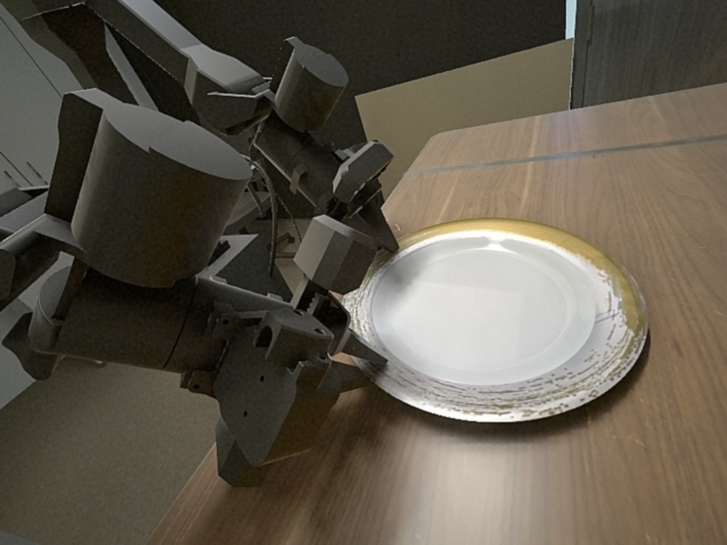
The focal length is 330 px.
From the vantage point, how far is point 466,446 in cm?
22.5

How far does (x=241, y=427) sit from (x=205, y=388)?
3.6 centimetres

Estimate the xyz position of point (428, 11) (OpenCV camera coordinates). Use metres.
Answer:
(0.309, -1.241, 1.557)

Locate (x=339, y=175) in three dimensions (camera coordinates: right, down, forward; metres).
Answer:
(-0.023, -0.092, 0.309)

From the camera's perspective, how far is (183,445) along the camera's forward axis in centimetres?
136.3

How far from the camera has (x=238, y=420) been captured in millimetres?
161

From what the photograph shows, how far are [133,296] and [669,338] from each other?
0.348 meters

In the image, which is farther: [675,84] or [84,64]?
[675,84]

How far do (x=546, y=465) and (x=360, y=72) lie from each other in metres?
2.079

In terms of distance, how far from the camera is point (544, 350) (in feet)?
0.849

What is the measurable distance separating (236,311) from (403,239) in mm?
259

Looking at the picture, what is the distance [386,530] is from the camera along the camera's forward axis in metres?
0.201

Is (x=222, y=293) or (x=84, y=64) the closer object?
(x=222, y=293)

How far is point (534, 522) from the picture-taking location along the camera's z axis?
0.602 feet

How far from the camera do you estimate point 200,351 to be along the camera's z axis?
6.87 inches

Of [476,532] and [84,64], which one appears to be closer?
[476,532]

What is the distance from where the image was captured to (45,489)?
1.394m
